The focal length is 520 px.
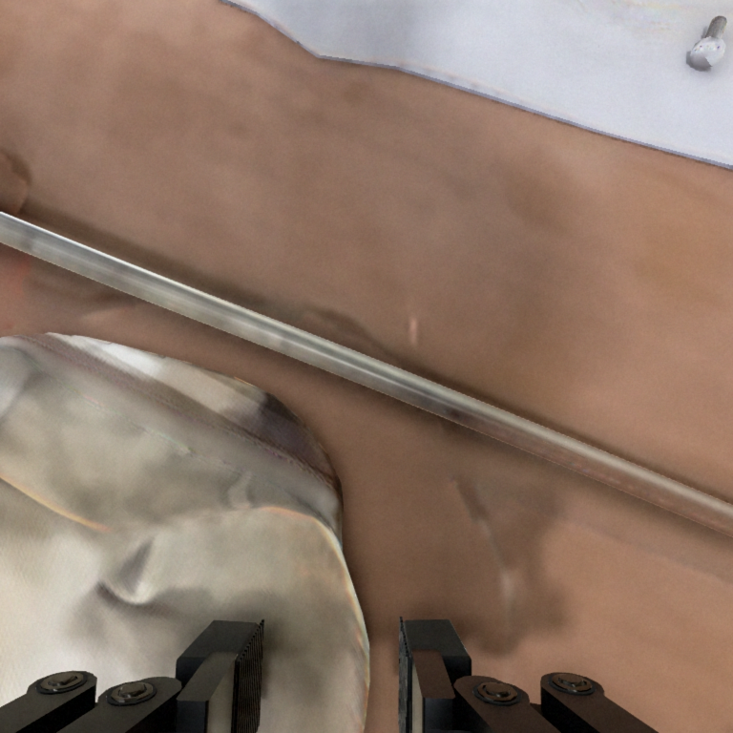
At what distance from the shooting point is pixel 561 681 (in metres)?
0.064

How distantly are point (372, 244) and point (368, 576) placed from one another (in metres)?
0.068

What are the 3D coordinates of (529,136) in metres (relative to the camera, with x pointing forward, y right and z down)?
(0.115, 0.036, -0.051)

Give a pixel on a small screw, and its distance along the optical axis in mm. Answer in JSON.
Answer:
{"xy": [701, 51], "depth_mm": 112}

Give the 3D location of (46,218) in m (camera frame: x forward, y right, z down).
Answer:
(0.111, -0.068, -0.032)

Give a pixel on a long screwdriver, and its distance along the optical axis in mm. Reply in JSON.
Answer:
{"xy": [634, 473], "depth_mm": 94}

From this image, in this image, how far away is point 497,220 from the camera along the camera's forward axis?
11.2 cm

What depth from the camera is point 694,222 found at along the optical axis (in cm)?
11.3

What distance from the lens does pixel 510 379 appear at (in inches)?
4.24

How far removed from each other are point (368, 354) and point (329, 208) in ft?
0.108

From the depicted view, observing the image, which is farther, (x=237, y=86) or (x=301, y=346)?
(x=237, y=86)

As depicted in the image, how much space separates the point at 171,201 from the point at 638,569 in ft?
0.400

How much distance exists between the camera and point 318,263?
0.111 meters

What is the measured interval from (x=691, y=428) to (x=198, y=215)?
4.42 inches

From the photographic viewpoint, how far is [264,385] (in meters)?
0.107

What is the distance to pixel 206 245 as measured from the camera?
11.1 cm

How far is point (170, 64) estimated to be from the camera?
0.383 ft
